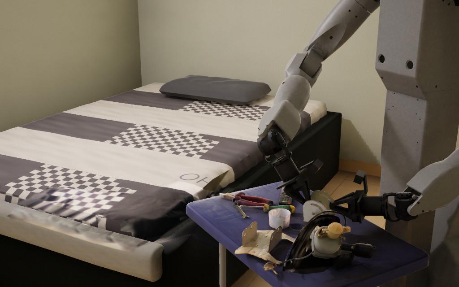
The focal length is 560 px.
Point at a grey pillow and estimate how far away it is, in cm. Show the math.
Position in the image: (245, 98)
Edges: (166, 82), (265, 95)
Size in pixels = √((265 − 166)² + (95 − 82)²) = 100 px
Actual size ≈ 69.0 cm
Distance = focal length × actual size ÷ size in pixels = 560 × 69.0 ÷ 100 = 386.4 cm
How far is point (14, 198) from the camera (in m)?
2.353
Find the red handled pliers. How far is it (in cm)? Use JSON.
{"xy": [237, 197], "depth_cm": 186.3}
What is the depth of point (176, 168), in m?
2.567
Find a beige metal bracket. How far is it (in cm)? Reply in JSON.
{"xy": [257, 246], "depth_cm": 154.7}
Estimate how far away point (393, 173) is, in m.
1.877
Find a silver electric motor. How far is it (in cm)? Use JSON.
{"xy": [324, 235], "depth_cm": 144.3}
